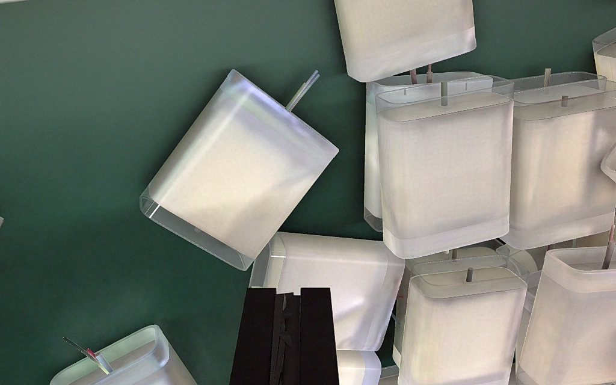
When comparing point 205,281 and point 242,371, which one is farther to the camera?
point 205,281

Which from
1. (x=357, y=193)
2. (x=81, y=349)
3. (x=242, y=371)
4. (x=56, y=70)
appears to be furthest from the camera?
(x=357, y=193)

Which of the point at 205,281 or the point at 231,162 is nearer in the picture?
the point at 231,162

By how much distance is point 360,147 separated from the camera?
0.656 ft

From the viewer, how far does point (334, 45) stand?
0.18m

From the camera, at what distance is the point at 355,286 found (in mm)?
198

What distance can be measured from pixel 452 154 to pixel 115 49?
10.5 centimetres

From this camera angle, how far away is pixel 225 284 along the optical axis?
0.20m

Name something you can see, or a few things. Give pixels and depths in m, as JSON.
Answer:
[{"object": "white rectangular block", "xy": [421, 189], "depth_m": 0.170}]

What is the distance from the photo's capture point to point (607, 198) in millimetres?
193

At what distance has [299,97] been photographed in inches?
6.93

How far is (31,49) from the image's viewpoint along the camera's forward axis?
0.16m

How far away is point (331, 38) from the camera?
18.3 centimetres

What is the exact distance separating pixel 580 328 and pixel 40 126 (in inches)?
7.22

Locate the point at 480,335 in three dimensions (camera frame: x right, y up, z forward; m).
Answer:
(0.061, -0.051, 0.199)

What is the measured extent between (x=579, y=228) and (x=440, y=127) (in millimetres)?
70

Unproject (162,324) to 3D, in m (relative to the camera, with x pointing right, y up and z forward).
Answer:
(-0.053, -0.048, 0.203)

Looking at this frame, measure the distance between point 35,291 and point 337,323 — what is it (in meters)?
0.10
